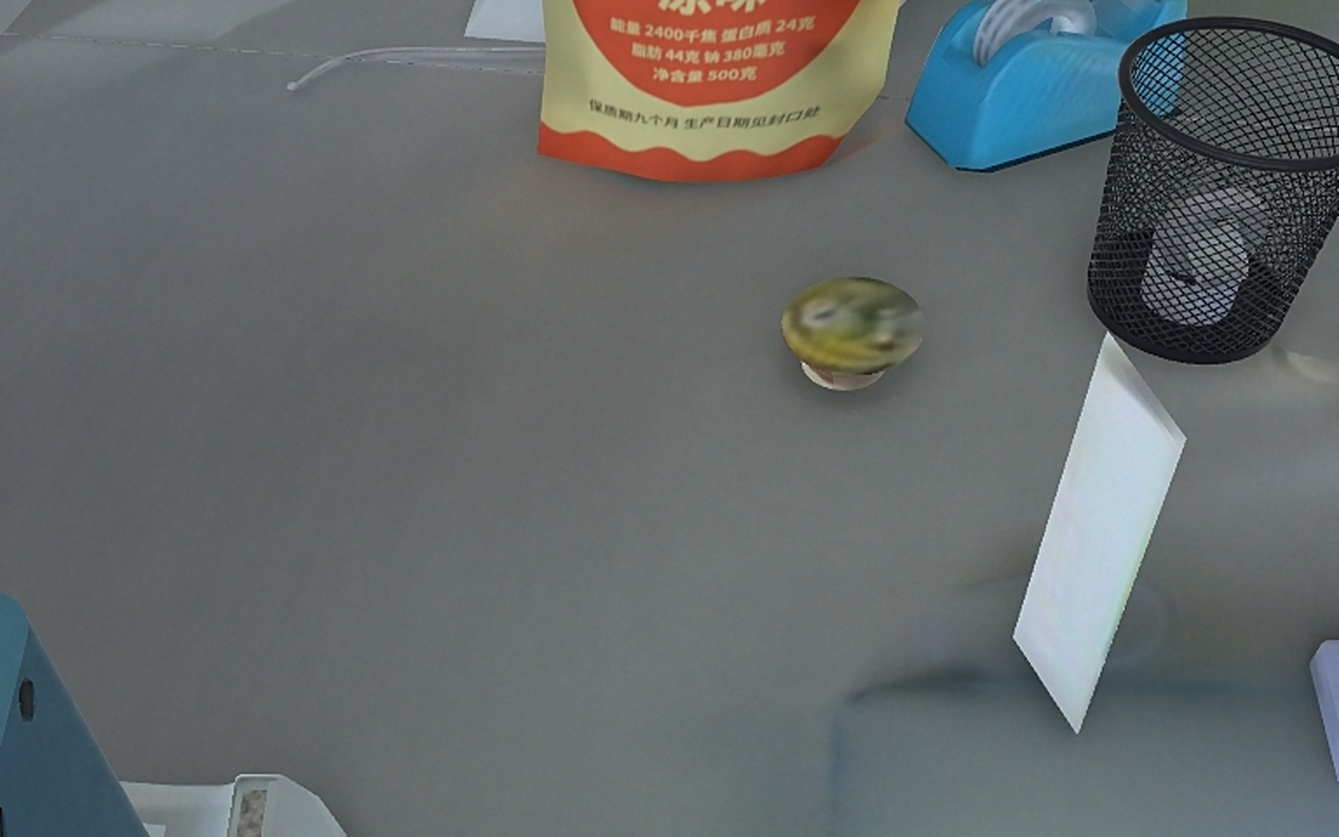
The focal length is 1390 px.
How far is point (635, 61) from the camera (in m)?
0.57
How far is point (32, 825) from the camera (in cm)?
16.7
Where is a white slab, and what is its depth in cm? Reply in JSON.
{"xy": [1102, 558], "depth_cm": 34.6}
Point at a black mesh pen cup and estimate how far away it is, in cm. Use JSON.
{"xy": [1203, 342], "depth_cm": 50.9}
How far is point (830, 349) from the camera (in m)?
0.49
